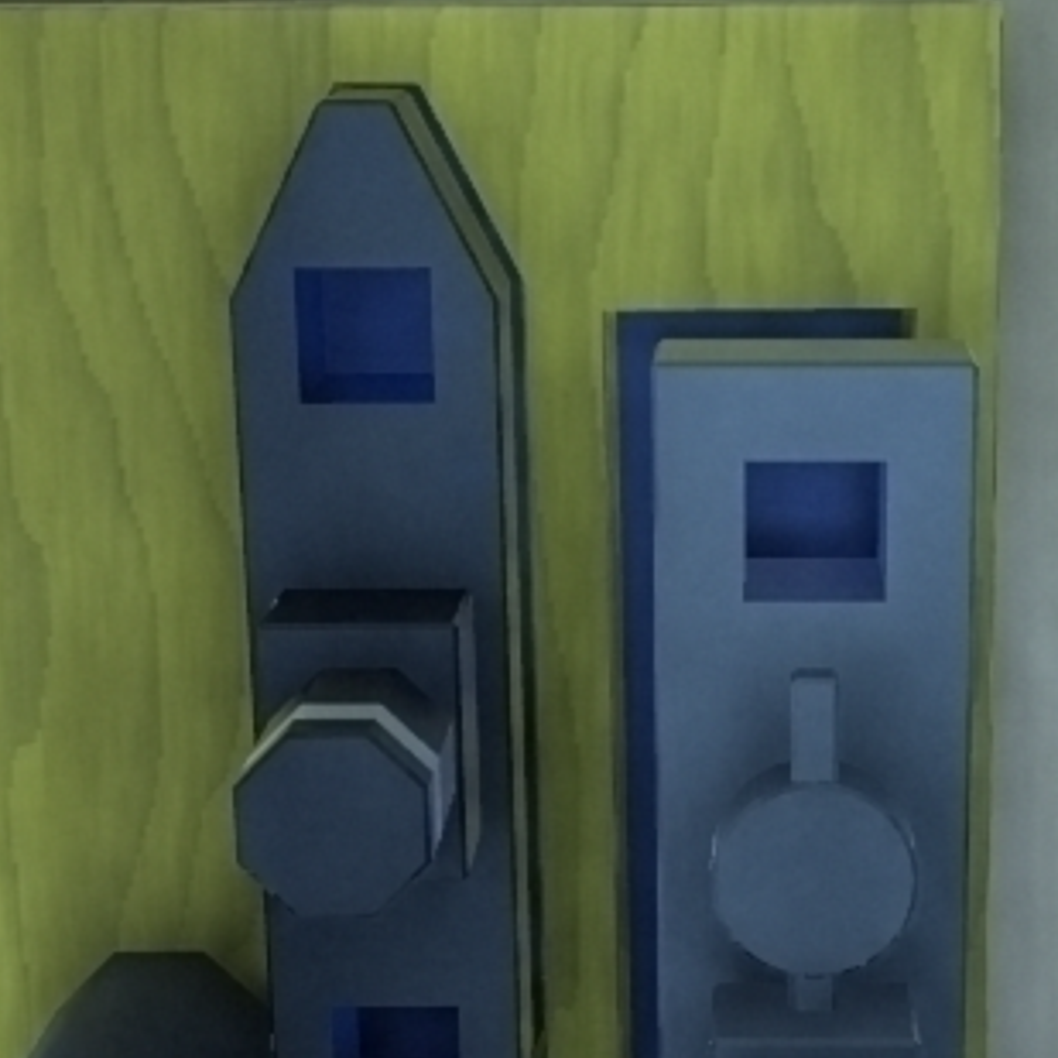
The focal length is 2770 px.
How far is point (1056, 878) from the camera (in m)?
0.178
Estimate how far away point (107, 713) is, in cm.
16.6
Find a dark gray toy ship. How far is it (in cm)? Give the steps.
Pixel: (381, 830)
Opposite edges: (250, 678), (520, 670)
Span in the image = √((520 − 250)² + (678 − 670)²) = 270 px
Physical span ≈ 1.5 cm
Depth = focal length × physical span / span in the image = 2770 × 1.5 / 270 = 15.4 cm
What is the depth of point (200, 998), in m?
0.165
